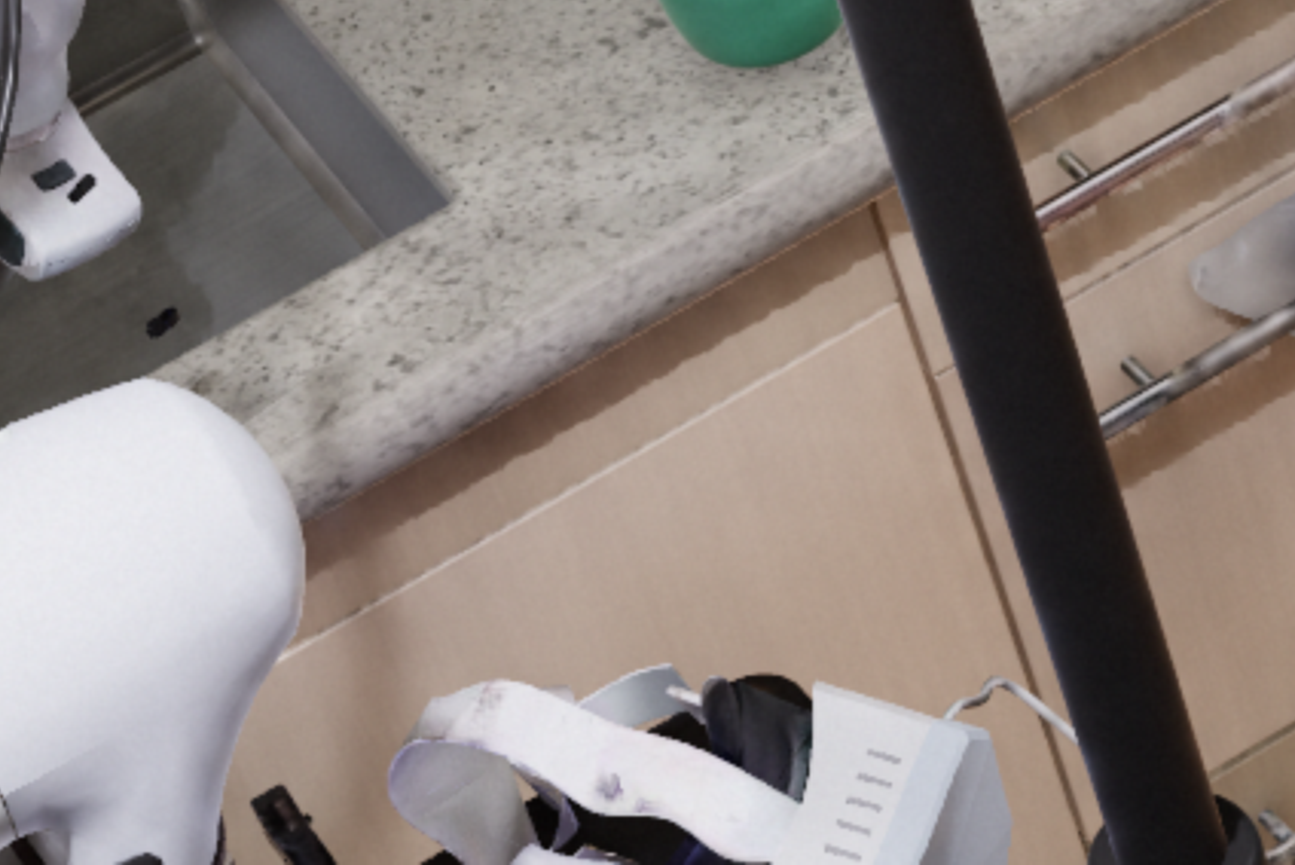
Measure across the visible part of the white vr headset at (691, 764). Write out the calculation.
Real span: about 22.3 cm
Opposite edges: (390, 764), (994, 764)
Apparent span = 994 - 390 = 604 px
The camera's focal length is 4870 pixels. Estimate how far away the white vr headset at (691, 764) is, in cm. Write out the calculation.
Depth = focal length * real span / apparent span = 4870 * 22.3 / 604 = 179.8 cm
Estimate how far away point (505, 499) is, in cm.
201.3
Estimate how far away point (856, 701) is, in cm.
177.2
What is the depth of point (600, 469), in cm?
202.8
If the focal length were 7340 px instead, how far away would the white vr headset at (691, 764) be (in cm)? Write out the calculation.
Depth = focal length * real span / apparent span = 7340 * 22.3 / 604 = 271.0 cm
